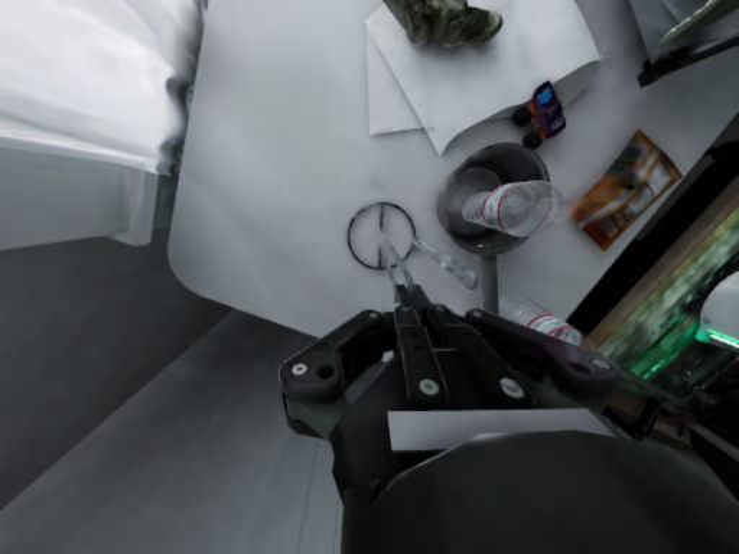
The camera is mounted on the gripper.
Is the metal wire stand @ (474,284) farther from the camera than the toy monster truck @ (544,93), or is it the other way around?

toy monster truck

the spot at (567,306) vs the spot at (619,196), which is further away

spot at (567,306)

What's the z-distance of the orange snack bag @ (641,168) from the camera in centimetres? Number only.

35.8

